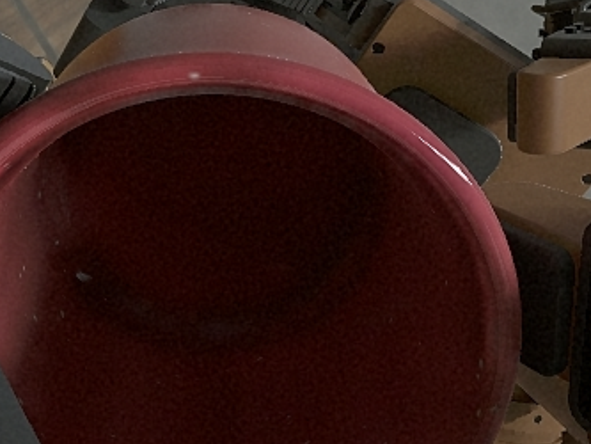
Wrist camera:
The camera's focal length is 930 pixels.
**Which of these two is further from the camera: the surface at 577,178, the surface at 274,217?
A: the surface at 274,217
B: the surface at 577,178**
B

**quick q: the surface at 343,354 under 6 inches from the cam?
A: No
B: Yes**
A

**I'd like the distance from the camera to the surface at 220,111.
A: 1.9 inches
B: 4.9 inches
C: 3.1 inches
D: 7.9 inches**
D

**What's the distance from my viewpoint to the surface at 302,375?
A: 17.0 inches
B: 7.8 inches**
B

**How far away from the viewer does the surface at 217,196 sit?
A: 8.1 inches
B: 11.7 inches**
A

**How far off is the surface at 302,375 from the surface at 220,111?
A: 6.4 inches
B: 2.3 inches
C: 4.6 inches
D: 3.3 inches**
B

